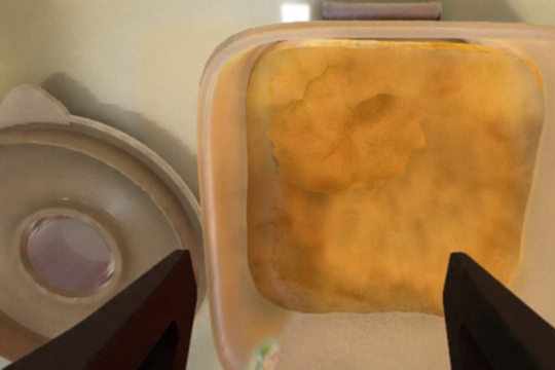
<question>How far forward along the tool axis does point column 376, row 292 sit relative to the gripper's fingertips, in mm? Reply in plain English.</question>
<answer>For the fingertips to be even with point column 376, row 292, the arm must advance 48 millimeters.</answer>
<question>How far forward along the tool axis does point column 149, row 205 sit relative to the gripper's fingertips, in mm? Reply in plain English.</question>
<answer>For the fingertips to be even with point column 149, row 205, the arm must advance 114 millimeters.</answer>
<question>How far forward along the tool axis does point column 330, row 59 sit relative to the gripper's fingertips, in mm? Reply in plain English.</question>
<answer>For the fingertips to be even with point column 330, row 59, the arm must advance 67 millimeters.</answer>
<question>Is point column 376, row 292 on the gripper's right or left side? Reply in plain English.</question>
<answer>To center on point column 376, row 292, the arm must translate right.</answer>
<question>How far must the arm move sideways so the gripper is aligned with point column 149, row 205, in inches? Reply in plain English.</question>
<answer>The horizontal offset in the image from the tool tip to point column 149, row 205 is 3.3 inches left.</answer>
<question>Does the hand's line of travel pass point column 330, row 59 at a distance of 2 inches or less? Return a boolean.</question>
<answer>true</answer>
